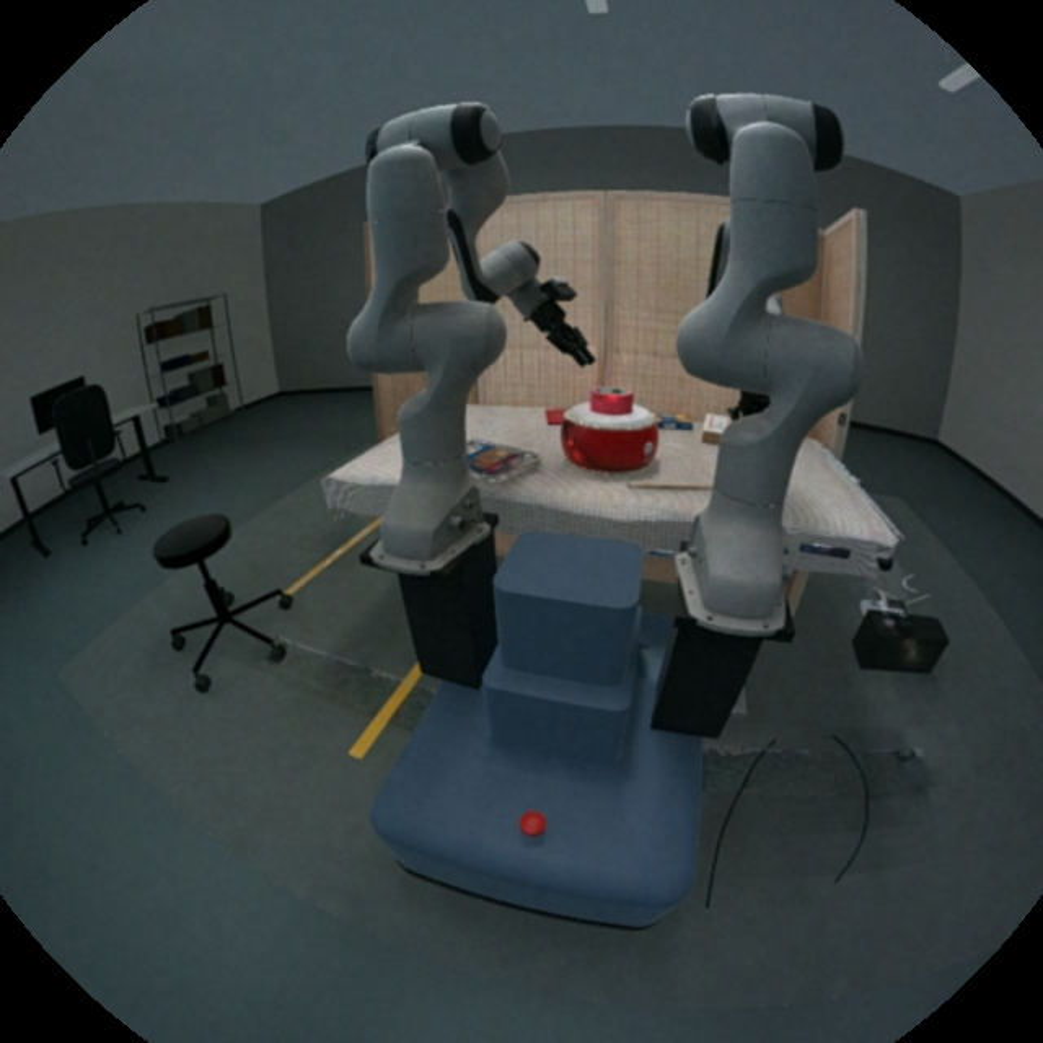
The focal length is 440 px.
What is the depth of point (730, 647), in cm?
62.3
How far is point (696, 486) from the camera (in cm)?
91.6
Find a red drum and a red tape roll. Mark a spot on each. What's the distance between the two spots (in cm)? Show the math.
Red drum: pixel (634, 439), depth ≈ 94.8 cm
Red tape roll: pixel (605, 403), depth ≈ 97.3 cm
Gap in the image plane ≈ 10.6 cm
Depth gap = 97.3 - 94.8 = 2.5 cm
Distance = √(gap in the image plane² + depth gap²) = √(10.6² + 2.5²) = 10.9 cm
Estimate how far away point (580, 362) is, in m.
0.927
